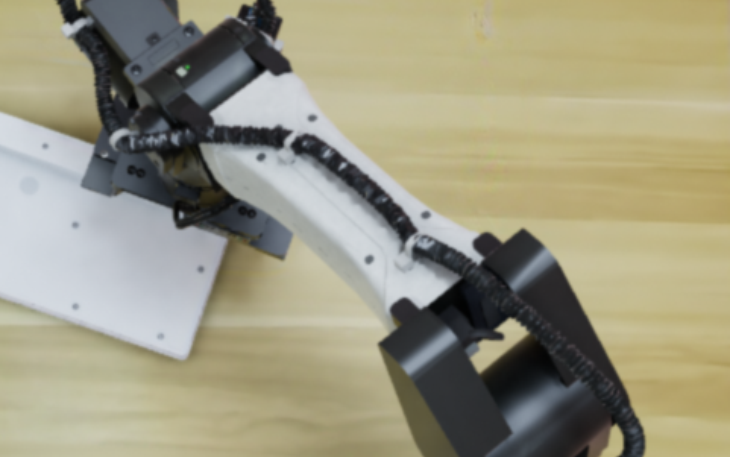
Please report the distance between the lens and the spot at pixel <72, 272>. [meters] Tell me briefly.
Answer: Roughly 1.23m from the viewpoint.
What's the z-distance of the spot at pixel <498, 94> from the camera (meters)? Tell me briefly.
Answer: Looks like 1.31m.
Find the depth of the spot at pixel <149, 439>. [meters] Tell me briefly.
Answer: 1.23m.
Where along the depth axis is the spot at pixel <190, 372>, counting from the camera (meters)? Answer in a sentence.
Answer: I'd estimate 1.24m.
